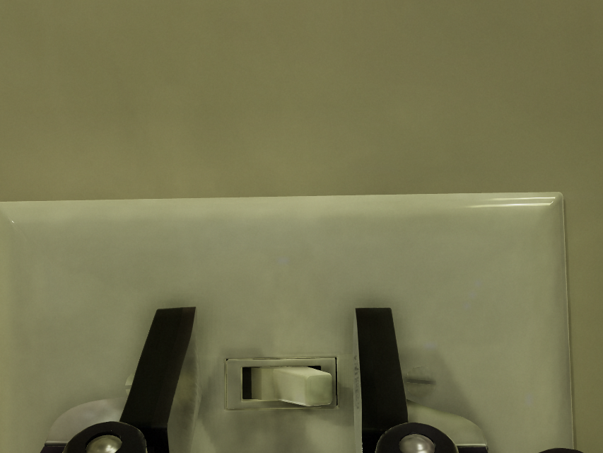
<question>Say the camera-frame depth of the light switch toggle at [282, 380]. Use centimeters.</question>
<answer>16.8</answer>
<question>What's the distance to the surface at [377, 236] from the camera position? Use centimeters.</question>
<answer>17.3</answer>
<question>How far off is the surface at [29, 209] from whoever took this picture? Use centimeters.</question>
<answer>17.6</answer>
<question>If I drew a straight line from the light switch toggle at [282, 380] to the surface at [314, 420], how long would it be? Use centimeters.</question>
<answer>1.2</answer>
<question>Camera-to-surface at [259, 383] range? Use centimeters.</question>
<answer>17.2</answer>
